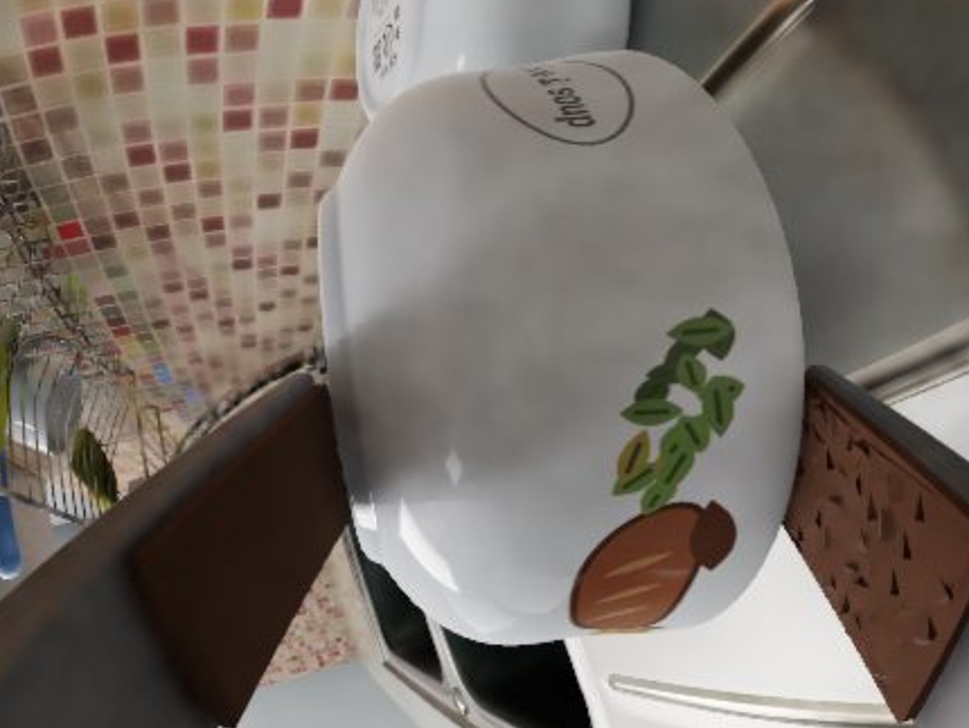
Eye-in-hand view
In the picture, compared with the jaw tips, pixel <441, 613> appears lower.
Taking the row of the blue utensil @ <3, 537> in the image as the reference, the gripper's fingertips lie above it.
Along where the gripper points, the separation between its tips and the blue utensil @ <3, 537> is 11.5 cm.
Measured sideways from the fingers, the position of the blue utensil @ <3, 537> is 36.4 cm left.
